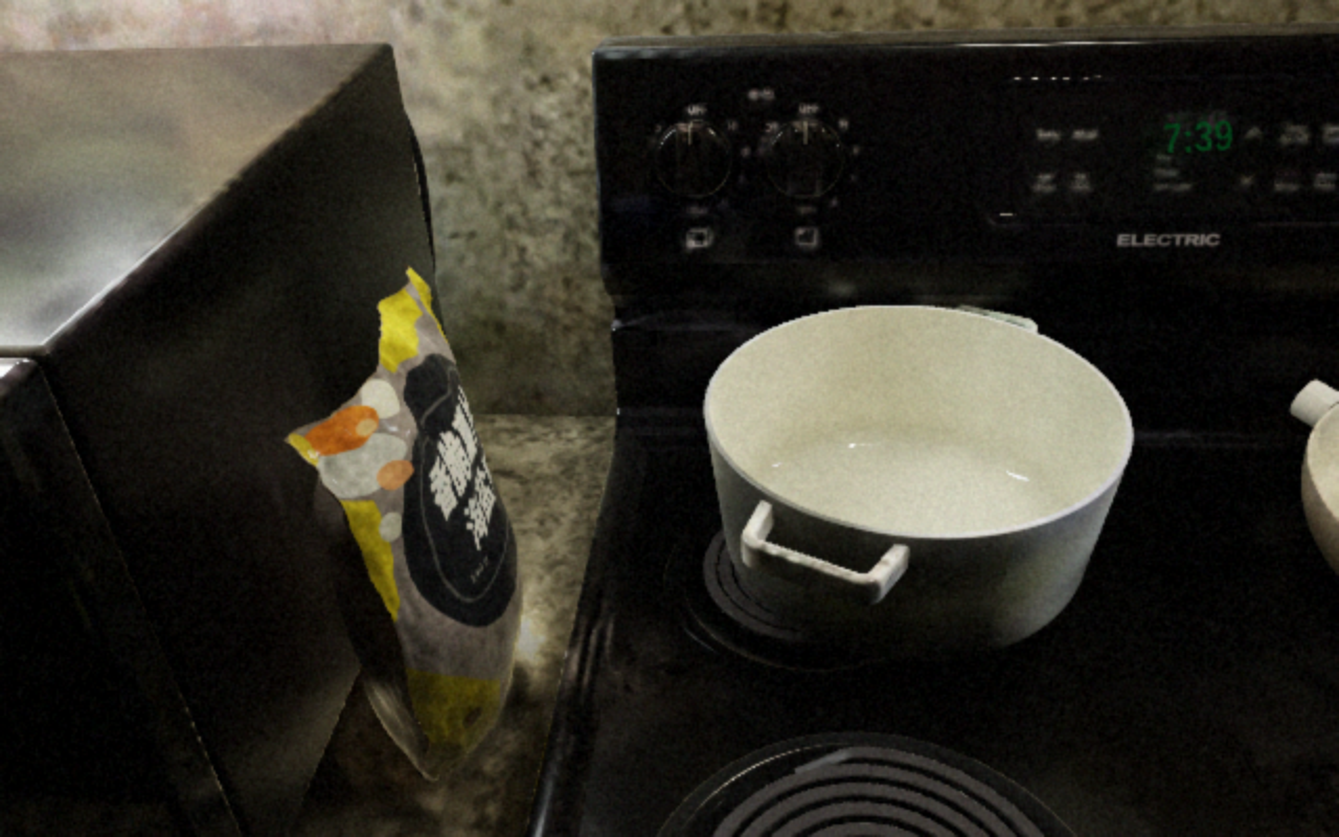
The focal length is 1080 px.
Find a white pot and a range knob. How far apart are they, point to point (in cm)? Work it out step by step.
White pot: pixel (856, 471), depth: about 75.6 cm
Range knob: pixel (701, 147), depth: about 69.1 cm
Offset across the image: about 23.8 cm
Depth offset = 75.6 - 69.1 = 6.5 cm
Distance = sqrt(offset across the image^2 + depth offset^2) = sqrt(23.8^2 + 6.5^2) = 24.7 cm
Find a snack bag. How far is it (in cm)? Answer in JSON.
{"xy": [423, 572], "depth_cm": 55.5}
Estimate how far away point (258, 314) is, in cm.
56.3
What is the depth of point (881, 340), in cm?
74.8
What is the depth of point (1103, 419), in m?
0.649
